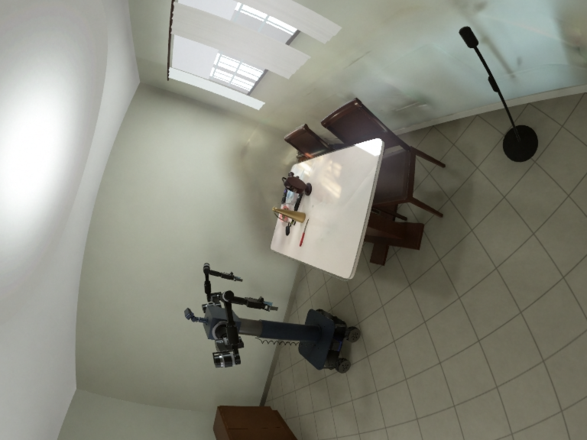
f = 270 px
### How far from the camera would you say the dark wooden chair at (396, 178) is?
1.72 meters

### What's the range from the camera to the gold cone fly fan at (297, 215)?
1.98 meters

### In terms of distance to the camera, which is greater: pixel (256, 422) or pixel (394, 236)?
Pixel (256, 422)

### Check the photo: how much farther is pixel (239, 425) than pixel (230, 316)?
0.91 meters

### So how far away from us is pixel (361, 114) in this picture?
1.59 meters

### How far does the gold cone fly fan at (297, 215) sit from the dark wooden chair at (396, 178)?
0.75 meters

